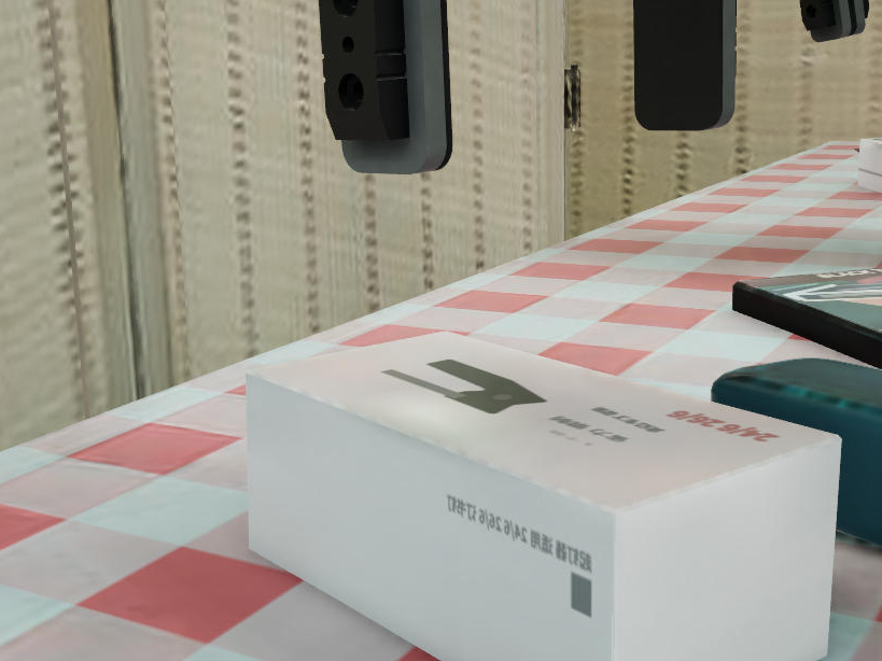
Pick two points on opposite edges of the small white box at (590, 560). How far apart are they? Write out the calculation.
Actual size ~ 13.7 cm
Edge pixels: (247, 470), (829, 624)
Size in the image = sqrt((829 - 247)**2 + (624 - 470)**2) = 602 px
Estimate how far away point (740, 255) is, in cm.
69.2
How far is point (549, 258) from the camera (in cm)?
70.8
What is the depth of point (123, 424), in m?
0.441
